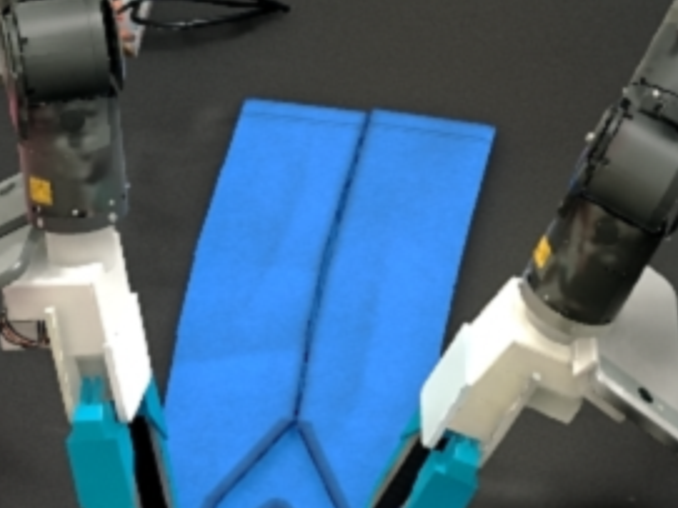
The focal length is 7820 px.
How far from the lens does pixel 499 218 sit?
185.37 inches

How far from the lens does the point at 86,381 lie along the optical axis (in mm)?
4365

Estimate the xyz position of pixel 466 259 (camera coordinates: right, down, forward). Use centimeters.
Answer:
(7.6, 0.3, 467.7)

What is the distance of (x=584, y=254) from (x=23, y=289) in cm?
31.6

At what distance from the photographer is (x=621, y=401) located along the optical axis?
4.289 m

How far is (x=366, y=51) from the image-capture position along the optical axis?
484.1 cm

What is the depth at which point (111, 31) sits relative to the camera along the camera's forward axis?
14.128ft

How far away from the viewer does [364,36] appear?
15.922ft

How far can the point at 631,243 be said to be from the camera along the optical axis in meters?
4.263

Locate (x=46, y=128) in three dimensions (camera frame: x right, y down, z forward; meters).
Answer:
(-0.161, -0.069, 4.292)

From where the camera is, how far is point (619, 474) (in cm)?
452.0

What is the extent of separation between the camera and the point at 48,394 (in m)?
4.573

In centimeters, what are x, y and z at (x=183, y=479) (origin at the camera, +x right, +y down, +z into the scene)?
(-8.9, 13.0, 449.8)
